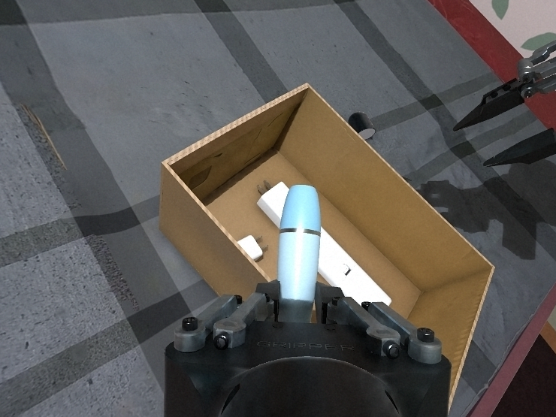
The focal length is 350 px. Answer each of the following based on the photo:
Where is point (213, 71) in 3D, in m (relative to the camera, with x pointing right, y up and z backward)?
(-0.098, 0.207, -0.530)

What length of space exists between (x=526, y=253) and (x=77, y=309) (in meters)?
0.658

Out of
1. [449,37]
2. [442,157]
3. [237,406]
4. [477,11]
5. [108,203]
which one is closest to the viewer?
[237,406]

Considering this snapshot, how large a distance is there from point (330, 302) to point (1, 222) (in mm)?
334

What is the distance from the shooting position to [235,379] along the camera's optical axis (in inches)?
3.78

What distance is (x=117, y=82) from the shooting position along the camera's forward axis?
45.7 centimetres

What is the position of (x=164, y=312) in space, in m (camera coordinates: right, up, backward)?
(-0.113, -0.104, -0.354)

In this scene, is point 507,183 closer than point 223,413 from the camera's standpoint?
No

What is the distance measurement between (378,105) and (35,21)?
20.89 inches

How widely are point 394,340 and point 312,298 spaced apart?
0.326ft

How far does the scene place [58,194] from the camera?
0.365 m

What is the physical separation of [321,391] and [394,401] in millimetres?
30

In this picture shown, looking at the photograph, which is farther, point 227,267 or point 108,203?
point 108,203

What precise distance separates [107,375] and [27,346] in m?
0.069

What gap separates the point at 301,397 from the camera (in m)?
0.073

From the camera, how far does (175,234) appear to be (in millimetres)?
365

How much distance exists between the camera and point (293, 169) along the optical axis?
496 mm

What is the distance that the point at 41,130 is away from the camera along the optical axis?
15.35 inches

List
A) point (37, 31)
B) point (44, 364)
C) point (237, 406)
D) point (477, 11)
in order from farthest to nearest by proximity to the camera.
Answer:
1. point (477, 11)
2. point (37, 31)
3. point (44, 364)
4. point (237, 406)

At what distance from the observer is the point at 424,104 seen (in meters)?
0.675

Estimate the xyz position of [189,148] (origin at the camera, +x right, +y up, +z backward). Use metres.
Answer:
(-0.076, 0.052, -0.302)

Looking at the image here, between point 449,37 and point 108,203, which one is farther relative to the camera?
point 449,37

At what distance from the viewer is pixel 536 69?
0.840 ft
